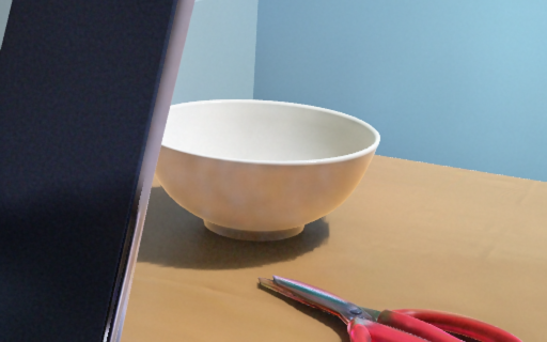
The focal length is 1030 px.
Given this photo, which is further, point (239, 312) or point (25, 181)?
point (239, 312)

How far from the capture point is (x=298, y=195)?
1.857 ft

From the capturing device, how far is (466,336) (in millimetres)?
499

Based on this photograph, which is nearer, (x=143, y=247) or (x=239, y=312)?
(x=239, y=312)

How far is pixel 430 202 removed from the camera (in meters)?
0.695

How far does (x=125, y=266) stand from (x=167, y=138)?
30.3cm

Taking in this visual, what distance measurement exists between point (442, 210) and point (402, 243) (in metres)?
0.075

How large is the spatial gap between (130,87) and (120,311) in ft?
0.254

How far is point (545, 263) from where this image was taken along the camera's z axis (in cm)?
59.9

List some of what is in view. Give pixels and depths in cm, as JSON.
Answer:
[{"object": "red scissors", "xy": [372, 324], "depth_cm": 48.2}, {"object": "china rice bowl", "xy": [243, 185], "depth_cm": 55.8}]

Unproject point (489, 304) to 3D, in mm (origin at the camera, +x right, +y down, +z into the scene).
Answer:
(113, 69, 539)

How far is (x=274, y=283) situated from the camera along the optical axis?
53.9 centimetres

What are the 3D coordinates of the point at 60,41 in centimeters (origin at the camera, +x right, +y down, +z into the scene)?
(-7.7, -4.7, 37.1)

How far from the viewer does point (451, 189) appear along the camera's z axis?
0.726 meters

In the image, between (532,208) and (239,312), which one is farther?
(532,208)

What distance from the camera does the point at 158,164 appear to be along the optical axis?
58.4cm

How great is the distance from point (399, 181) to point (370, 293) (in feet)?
0.679

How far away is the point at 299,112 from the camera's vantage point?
2.230 feet
